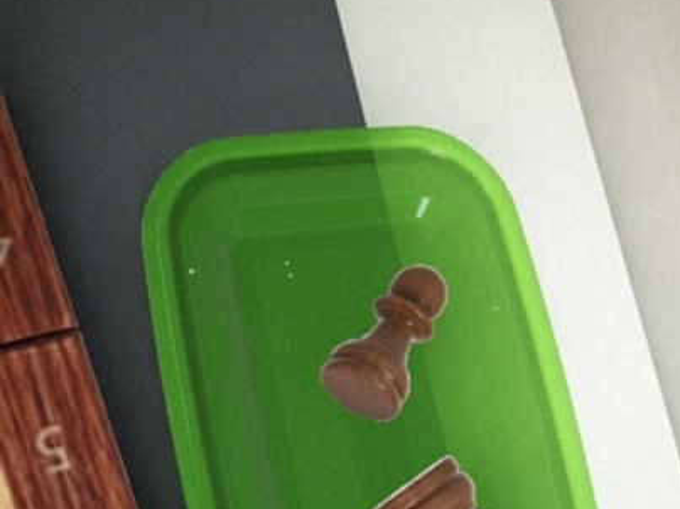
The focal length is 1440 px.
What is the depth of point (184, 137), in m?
0.269
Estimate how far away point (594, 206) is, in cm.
29.7
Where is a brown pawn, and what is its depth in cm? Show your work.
Pixel: (382, 386)
Opposite edges: (349, 409), (429, 266)
Apparent size = sqrt((429 - 349)^2 + (409 - 266)^2) = 164 px
Physical size ≈ 3.0 cm
Distance from the camera = focal length * physical size / apparent size = 1440 * 3.0 / 164 = 26.3 cm
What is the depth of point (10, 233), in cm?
22.5
